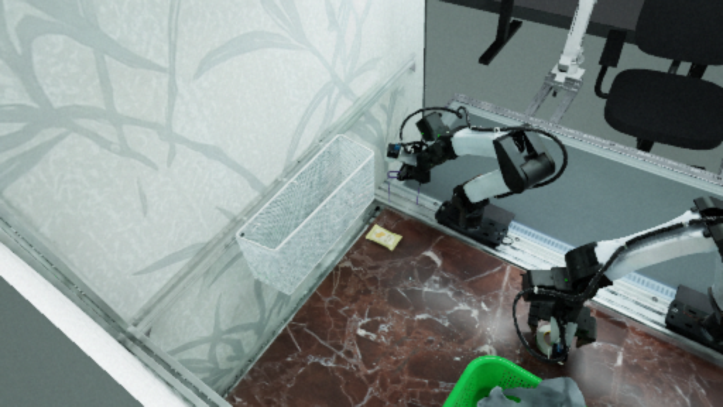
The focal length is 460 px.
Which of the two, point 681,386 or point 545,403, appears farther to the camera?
point 681,386

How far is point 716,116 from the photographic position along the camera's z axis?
6.430 feet

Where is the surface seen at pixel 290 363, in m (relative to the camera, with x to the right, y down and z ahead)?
(-0.171, 0.385, 1.111)

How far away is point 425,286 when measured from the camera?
122.0cm

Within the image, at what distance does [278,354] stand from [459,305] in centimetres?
46.5

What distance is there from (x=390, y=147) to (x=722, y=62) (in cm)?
174.1

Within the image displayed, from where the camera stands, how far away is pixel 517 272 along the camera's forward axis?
48.22 inches

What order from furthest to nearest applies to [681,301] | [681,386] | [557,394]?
1. [681,301]
2. [681,386]
3. [557,394]

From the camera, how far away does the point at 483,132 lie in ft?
3.497

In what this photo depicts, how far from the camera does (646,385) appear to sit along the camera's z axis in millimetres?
1015

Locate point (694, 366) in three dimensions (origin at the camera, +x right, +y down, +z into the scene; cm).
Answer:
(74.1, 36.4, 103.3)

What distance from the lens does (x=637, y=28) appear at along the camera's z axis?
2099 millimetres

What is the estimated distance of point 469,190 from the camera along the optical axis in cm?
118.0

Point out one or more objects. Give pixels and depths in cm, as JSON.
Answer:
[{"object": "white wire mesh basket", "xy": [264, 253], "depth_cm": 91.2}, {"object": "yellow snack packet", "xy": [383, 236], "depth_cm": 131.5}]

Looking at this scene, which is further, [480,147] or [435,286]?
[435,286]

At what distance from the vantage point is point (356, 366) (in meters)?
1.094

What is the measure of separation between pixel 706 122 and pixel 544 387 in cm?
164.6

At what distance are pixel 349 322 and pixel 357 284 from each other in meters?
0.112
